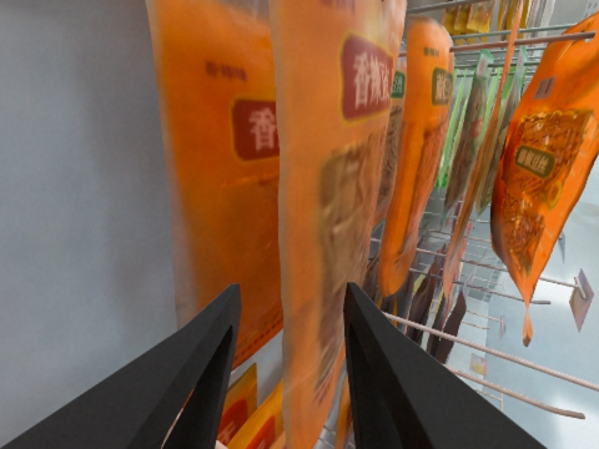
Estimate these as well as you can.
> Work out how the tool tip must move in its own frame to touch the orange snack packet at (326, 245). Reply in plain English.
The arm brings its fingertips to the orange snack packet at (326, 245) by translating the gripper 1.3cm right, 1.1cm up and 1.7cm forward.
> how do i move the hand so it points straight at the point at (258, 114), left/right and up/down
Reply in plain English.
To center the point at (258, 114) on the tool axis, the gripper moves 1.9cm left and 5.2cm up.
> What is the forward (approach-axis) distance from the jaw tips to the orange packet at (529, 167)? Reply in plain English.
Along the tool axis, the orange packet at (529, 167) sits beyond the tool tip by 19.2cm.
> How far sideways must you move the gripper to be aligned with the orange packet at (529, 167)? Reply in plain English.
Lining my fingers up with the orange packet at (529, 167) takes a sideways move of 21.4cm right.
